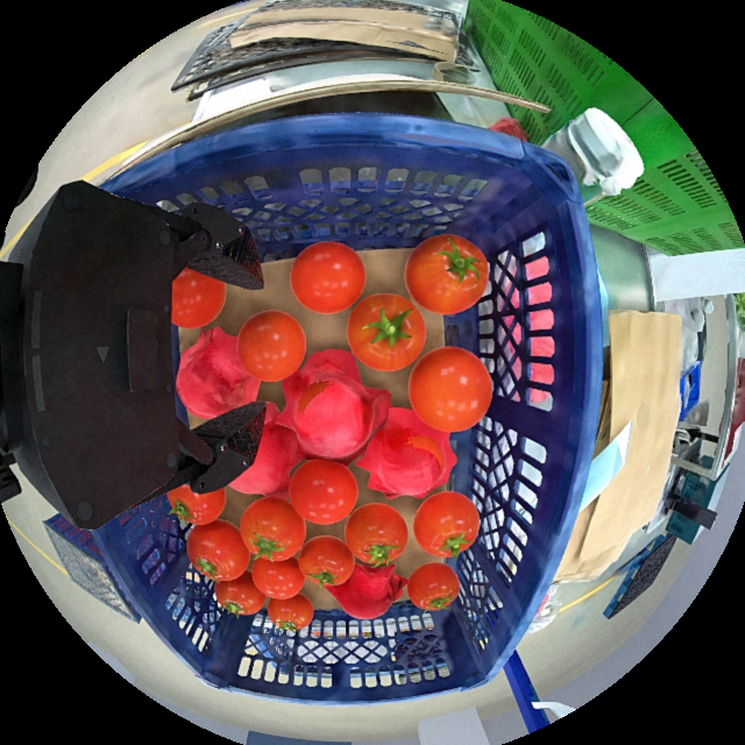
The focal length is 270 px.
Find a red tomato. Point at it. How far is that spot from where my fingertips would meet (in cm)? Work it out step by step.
Where the fingertips would meet: pixel (264, 345), depth ≈ 19.4 cm
Red tomato: pixel (278, 357), depth ≈ 19.2 cm
Forward = object depth - fingertip depth = 19.2 - 19.4 = -0.2 cm
Right of the fingertips ≈ 1.2 cm
Down from the fingertips ≈ 1.0 cm
Total distance = √(forward² + right² + down²) = √((-0.2)² + 1.2² + 1.0²) = 1.6 cm
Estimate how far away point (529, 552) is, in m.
0.144
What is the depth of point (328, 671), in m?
0.396
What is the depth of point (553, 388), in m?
0.140
